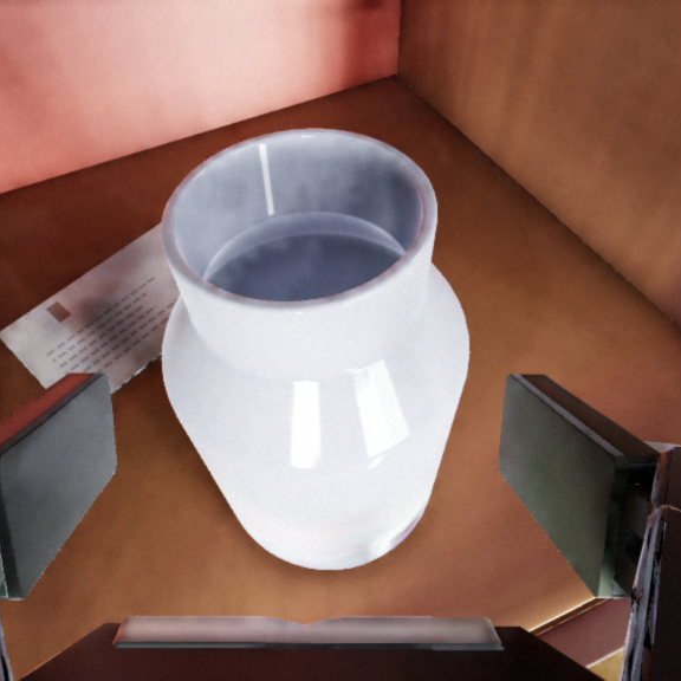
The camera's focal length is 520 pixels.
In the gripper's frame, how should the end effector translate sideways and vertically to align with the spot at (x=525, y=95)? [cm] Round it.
right 13 cm, up 11 cm
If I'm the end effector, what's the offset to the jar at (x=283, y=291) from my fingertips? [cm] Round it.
left 1 cm, up 1 cm, forward 8 cm
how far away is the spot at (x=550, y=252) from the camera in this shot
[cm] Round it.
approximately 29 cm
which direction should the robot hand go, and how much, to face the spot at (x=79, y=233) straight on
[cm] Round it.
left 15 cm, up 3 cm
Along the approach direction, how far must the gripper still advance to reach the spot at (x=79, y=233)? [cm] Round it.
approximately 24 cm
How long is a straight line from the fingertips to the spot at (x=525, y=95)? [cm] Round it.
approximately 27 cm
